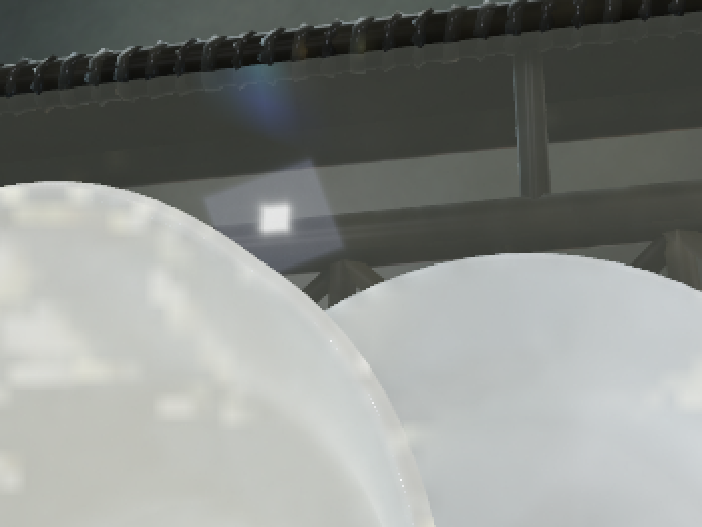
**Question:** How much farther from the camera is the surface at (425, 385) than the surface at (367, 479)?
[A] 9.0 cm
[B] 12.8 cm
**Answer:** [B] 12.8 cm

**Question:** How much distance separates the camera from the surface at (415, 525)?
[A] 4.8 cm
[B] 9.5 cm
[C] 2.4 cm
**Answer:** [B] 9.5 cm

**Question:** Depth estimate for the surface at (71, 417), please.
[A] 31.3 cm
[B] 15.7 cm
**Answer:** [B] 15.7 cm

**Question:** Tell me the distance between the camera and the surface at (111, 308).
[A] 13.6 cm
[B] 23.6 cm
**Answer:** [A] 13.6 cm

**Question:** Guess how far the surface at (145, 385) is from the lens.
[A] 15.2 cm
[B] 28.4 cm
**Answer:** [A] 15.2 cm

